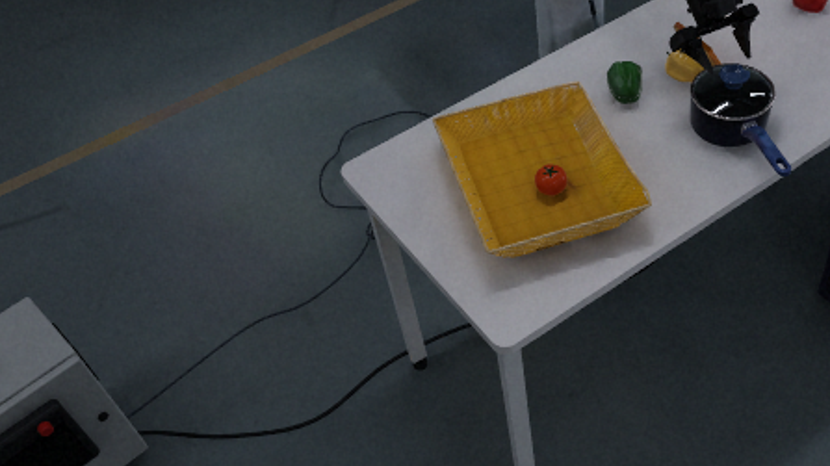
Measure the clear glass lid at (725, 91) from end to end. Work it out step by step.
Real size ≈ 17.2 cm
Edges: (690, 91), (775, 91)
Apparent size = 775 - 690 = 85 px
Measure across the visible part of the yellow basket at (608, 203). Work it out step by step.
Real size ≈ 32.5 cm
Edges: (462, 191), (617, 144)
Apparent size = sqrt((617 - 462)^2 + (191 - 144)^2) = 162 px
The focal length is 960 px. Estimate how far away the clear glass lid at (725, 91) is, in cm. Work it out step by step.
Depth = focal length * real size / apparent size = 960 * 17.2 / 85 = 194.3 cm
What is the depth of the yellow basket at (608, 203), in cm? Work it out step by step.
Depth = focal length * real size / apparent size = 960 * 32.5 / 162 = 192.6 cm
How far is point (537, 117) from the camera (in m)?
2.049
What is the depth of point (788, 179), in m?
2.943
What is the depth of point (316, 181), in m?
3.050
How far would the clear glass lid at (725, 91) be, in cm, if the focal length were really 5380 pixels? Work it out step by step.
Depth = focal length * real size / apparent size = 5380 * 17.2 / 85 = 1088.7 cm
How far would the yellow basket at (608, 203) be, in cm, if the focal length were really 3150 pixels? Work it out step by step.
Depth = focal length * real size / apparent size = 3150 * 32.5 / 162 = 631.9 cm
